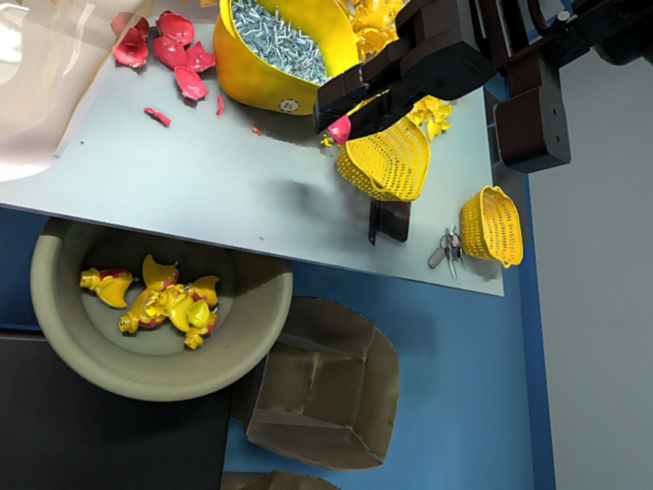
Q: Judging from the image, how far is the yellow mesh basket located at (367, 183) from the red shell fragment located at (195, 62)?
A: 12.2 inches or so.
Q: Judging from the image, how far is the yellow tub located at (267, 88) from pixel (18, 381)?
A: 27.0 inches or so.
Q: Judging from the image, how far is pixel (270, 394) from pixel (103, 462)?
A: 25.0 inches or so.
Q: Judging from the image, how far is pixel (423, 203) from pixel (306, 186)?
A: 12.2 inches or so.
Q: Judging from the image, how far is pixel (325, 21) from pixel (298, 235)?
A: 13.2 inches or so.
Q: Give me the depth of the red shell fragment located at (195, 62).
A: It's 17.6 inches away.
Q: Which object lies further away from the lens, the yellow tub located at (267, 88) or pixel (270, 394)?
A: Farther: pixel (270, 394)
